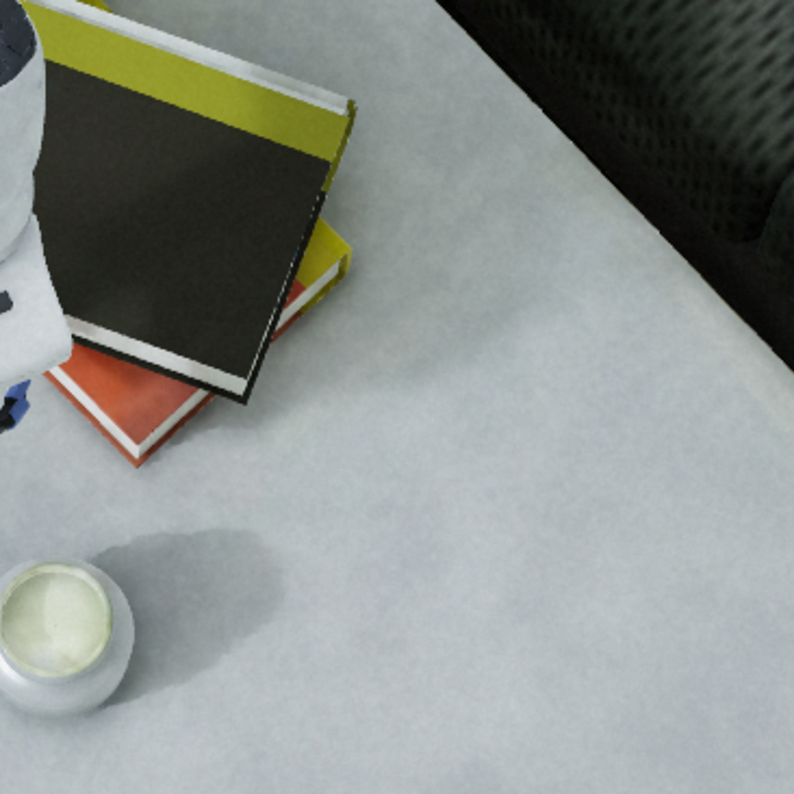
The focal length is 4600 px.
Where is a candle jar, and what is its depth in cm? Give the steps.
Position in the image: (37, 654)
Endpoints: (20, 564), (93, 708)
Size in the image = √((93 - 20)² + (708 - 564)²) = 161 px
Physical size ≈ 8.2 cm
Depth = focal length × physical size / size in the image = 4600 × 8.2 / 161 = 234.3 cm
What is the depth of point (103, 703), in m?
2.36
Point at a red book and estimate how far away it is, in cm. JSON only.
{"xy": [133, 400], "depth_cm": 235.9}
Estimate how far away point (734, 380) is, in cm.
242.6
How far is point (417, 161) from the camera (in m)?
2.45
